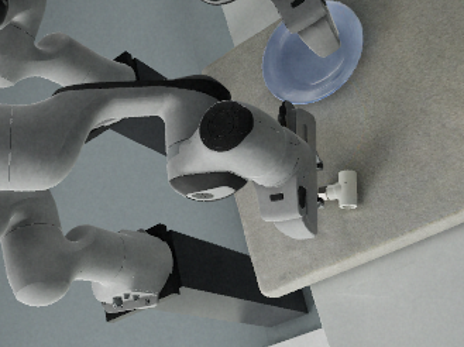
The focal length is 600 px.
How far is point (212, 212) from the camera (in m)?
2.15
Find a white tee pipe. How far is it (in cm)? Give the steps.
Location: (350, 202)
Edge pixels: (318, 189), (356, 189)
Apparent size = 356 - 318 = 38 px
True size ~ 6.5 cm
Depth = focal length * true size / apparent size = 600 * 6.5 / 38 = 102.6 cm
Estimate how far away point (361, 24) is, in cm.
108.8
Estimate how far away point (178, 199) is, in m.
2.25
